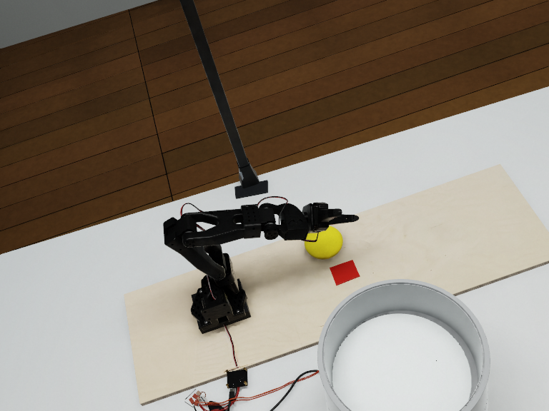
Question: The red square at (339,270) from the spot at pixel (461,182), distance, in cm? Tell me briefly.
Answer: Looks like 32 centimeters.

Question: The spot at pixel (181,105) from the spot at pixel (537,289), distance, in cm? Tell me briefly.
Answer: Close to 191 centimeters.

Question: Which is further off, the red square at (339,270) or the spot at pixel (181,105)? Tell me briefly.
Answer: Farther: the spot at pixel (181,105)

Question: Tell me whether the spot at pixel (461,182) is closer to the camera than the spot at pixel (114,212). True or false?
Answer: true

